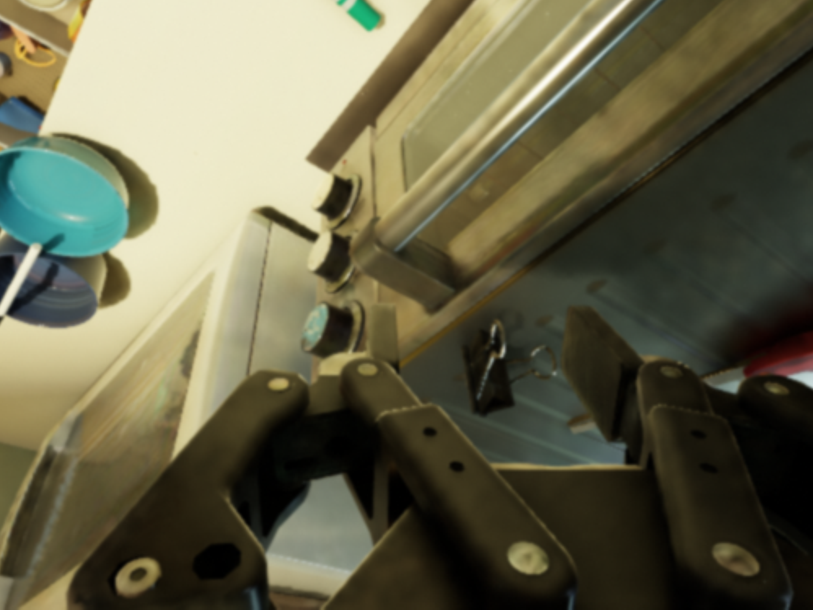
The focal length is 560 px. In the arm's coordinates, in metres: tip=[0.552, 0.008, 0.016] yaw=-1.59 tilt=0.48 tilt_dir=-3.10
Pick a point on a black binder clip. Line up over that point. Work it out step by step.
Black binder clip: at (489, 366)
Spot straight below the gripper: (448, 195)
Gap right in the picture ≈ 0.021 m
Gap up in the picture ≈ -0.066 m
Picture right, in the arm's axes = (cos(yaw), sin(yaw)) = (cos(-1.59), sin(-1.59)) = (-0.019, -1.000)
Picture up, in the arm's axes = (-sin(yaw), cos(yaw)) = (1.000, -0.019)
Move = gap right × picture right + gap up × picture up = 0.021 × (-0.019, -1.000) + (-0.066) × (1.000, -0.019) = (-0.066, -0.020) m
Goal = tip + move = (0.552, 0.008) + (-0.066, -0.020) = (0.486, -0.012) m
Distance to move = √((-0.066)² + (-0.020)²) = 0.069 m
Lined up to begin with (within 0.02 m)? 0.069 ≥ 0.02, so no
